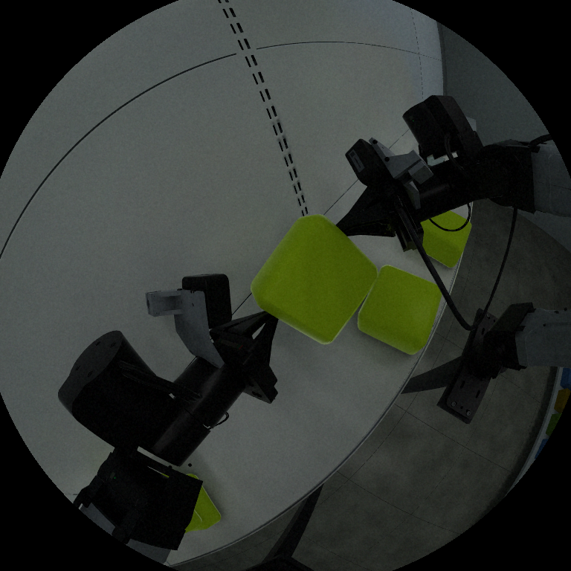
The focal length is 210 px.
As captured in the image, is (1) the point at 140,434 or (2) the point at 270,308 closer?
(1) the point at 140,434

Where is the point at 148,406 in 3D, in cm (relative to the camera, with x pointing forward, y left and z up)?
(10.2, 9.1, -8.0)

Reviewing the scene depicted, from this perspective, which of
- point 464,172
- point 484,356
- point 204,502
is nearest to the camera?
point 464,172

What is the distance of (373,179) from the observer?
0.485ft

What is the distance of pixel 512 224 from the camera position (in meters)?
0.10

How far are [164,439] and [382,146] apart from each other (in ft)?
1.02

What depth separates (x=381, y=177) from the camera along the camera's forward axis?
145mm

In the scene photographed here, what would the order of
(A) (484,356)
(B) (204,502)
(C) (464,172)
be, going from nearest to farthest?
1. (C) (464,172)
2. (A) (484,356)
3. (B) (204,502)

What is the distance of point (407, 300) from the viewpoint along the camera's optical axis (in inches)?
11.86

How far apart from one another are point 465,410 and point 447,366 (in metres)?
0.16

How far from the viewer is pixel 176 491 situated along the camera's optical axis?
0.263 feet

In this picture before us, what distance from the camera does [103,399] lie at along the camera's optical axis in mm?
78

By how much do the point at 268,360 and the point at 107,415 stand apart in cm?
17.5

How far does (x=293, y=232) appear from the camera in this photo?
0.24 meters

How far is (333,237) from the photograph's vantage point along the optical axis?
0.22m

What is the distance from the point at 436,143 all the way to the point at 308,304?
0.24 m

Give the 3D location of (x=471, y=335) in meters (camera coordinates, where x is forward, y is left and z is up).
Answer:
(0.275, -0.348, -0.094)

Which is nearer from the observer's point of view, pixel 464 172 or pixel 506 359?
pixel 464 172

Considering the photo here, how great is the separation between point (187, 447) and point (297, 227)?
251 millimetres

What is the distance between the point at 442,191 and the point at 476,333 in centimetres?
28.3

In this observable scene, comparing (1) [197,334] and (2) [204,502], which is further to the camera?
(2) [204,502]

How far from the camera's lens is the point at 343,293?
24.2cm

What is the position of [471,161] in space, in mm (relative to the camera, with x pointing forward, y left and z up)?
(121, -181, 121)
